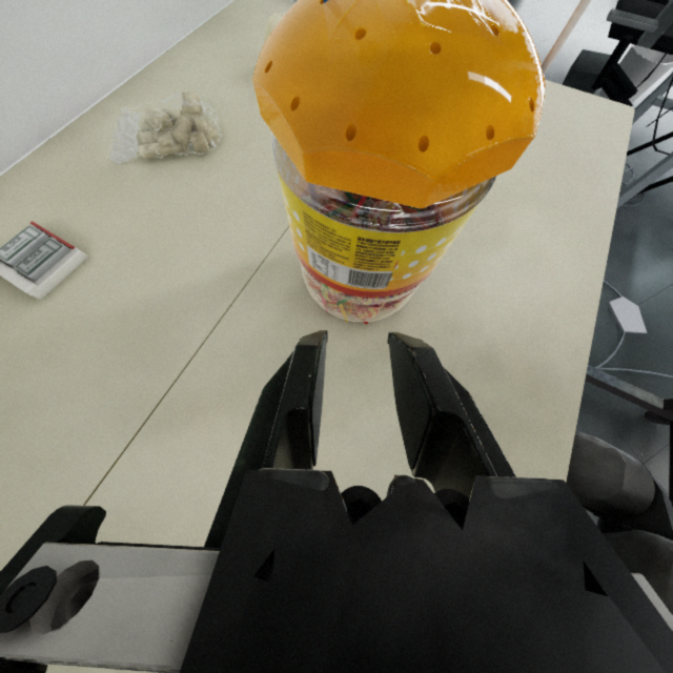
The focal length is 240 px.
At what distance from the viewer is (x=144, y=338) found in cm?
27.8

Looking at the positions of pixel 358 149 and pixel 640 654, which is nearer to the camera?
pixel 640 654

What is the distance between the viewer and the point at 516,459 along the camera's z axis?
246 millimetres

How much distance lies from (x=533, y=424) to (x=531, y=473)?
48 mm

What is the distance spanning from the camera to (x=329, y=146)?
104 millimetres

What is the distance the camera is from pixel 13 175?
351 mm

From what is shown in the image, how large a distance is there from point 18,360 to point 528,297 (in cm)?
59.5

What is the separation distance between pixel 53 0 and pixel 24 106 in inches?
5.70

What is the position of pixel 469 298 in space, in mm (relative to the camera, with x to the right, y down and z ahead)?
(166, -48, 304)

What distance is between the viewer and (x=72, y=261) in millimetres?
297

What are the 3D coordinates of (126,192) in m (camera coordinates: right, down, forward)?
(-0.297, -0.203, 0.345)

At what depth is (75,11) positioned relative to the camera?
1.168 ft

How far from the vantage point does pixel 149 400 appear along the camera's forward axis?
0.256 metres

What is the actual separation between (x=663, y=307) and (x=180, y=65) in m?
2.091

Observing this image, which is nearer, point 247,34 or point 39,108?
point 39,108

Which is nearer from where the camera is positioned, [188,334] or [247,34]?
[188,334]

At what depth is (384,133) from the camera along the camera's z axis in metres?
0.098
